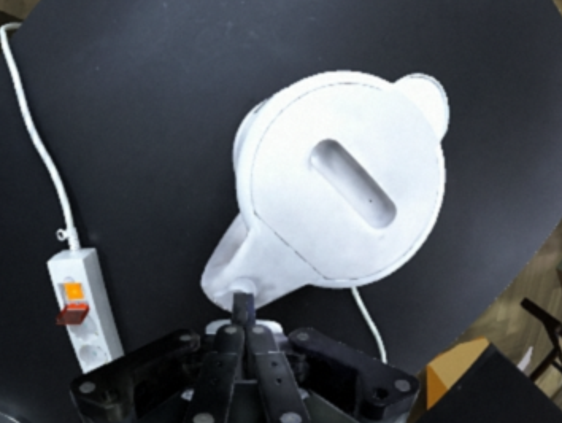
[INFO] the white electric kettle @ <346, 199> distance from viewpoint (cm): 18
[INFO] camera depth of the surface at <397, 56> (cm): 34
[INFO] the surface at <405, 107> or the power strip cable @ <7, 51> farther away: power strip cable @ <7, 51>
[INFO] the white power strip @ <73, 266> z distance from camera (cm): 31
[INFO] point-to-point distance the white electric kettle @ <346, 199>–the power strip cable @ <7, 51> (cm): 40
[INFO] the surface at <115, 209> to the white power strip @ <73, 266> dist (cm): 8
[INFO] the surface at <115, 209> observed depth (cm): 34
